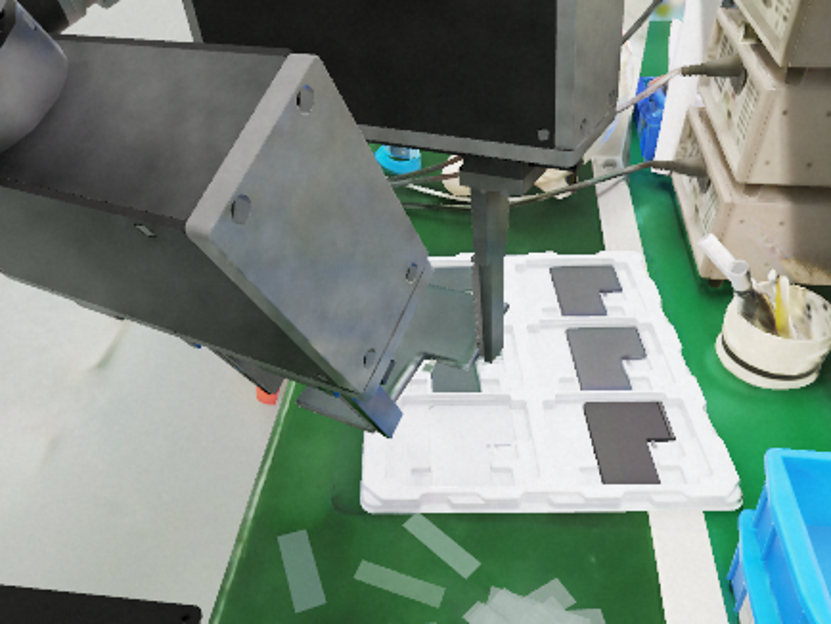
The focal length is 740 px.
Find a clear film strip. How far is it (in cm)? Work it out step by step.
Position in the image: (383, 579)
Endpoints: (358, 569), (441, 598)
Apparent size = √((441 - 358)² + (598 - 569)²) = 88 px
True size ≈ 6.1 cm
Depth = focal length × true size / apparent size = 740 × 6.1 / 88 = 51.3 cm
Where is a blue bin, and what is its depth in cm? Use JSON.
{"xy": [761, 590], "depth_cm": 42.9}
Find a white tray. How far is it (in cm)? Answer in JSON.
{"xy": [454, 466], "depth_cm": 58.3}
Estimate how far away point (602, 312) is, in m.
0.712
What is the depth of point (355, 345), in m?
0.177
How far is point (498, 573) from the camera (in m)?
0.515
